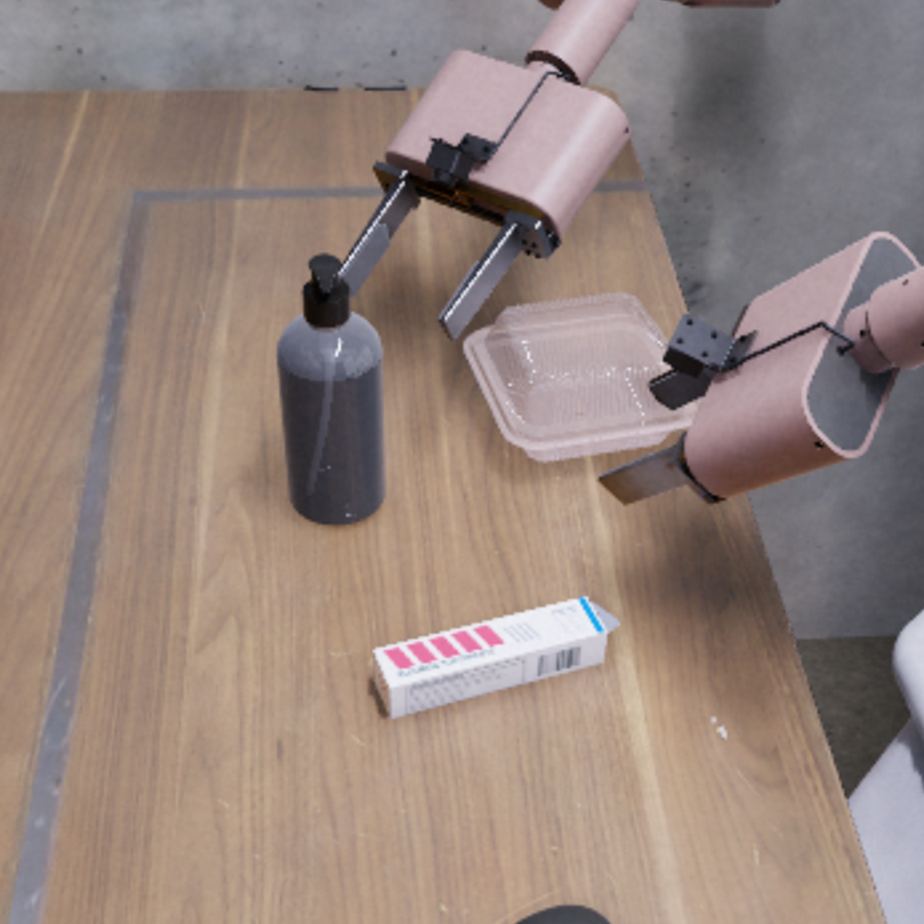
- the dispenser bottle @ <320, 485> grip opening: 67 millimetres
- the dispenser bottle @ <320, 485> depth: 959 millimetres
